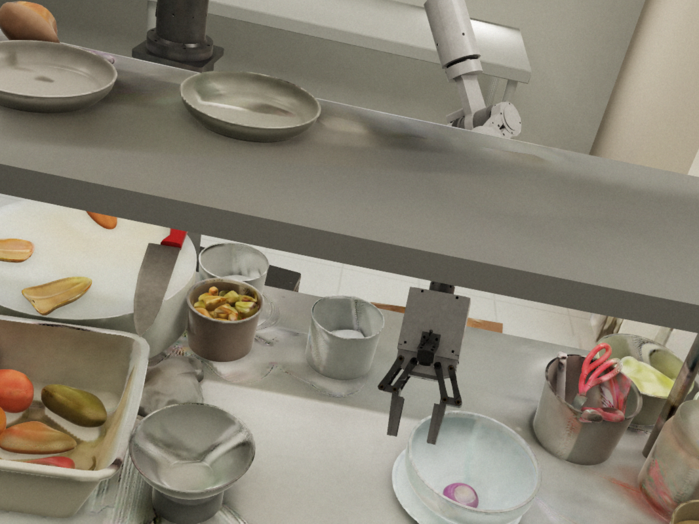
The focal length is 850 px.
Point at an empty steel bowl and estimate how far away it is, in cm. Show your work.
Position in the image: (213, 453)
Endpoints: (129, 451), (255, 451)
Size in pixels = 255 − 129 = 126 px
True size ≈ 15.6 cm
Distance from the camera = focal length × true size ÷ size in pixels = 850 × 15.6 ÷ 126 = 105.2 cm
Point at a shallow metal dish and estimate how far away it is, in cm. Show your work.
Position in the image: (213, 105)
Endpoints: (181, 97), (318, 116)
Size in pixels = √((318 − 181)² + (116 − 97)²) = 138 px
True size ≈ 16.6 cm
Distance from the camera = focal length × true size ÷ size in pixels = 850 × 16.6 ÷ 138 = 102.2 cm
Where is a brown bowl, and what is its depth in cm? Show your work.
Position in the image: (226, 345)
Endpoints: (225, 277), (225, 362)
Size in pixels = 362 − 277 = 85 px
True size ≈ 14.4 cm
Distance from the camera = focal length × true size ÷ size in pixels = 850 × 14.4 ÷ 85 = 144.0 cm
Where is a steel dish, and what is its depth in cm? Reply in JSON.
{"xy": [57, 65], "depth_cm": 104.5}
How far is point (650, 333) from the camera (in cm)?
296.7
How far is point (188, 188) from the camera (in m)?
0.861
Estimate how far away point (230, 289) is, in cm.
142.5
